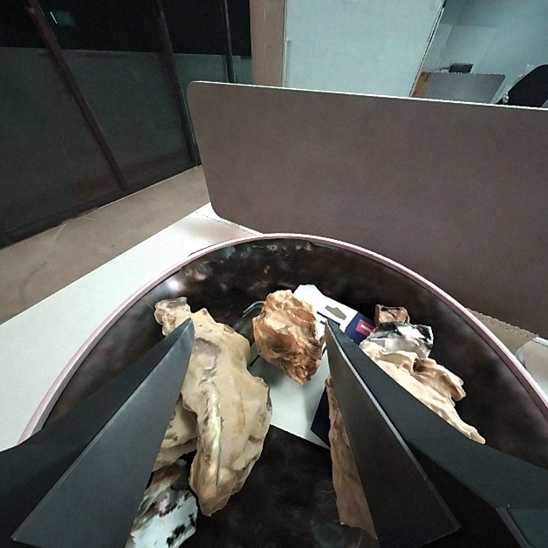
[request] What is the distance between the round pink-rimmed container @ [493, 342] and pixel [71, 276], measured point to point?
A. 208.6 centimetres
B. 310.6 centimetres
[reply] A.
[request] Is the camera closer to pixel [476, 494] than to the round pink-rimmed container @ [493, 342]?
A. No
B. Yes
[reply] B.
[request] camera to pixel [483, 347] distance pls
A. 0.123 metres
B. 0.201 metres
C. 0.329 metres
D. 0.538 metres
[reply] A.
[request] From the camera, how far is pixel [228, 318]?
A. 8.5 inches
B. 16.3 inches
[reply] A.
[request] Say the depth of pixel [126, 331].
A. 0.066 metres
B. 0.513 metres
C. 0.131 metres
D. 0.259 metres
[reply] C.
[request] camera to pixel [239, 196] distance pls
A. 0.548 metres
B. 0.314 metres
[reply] A.
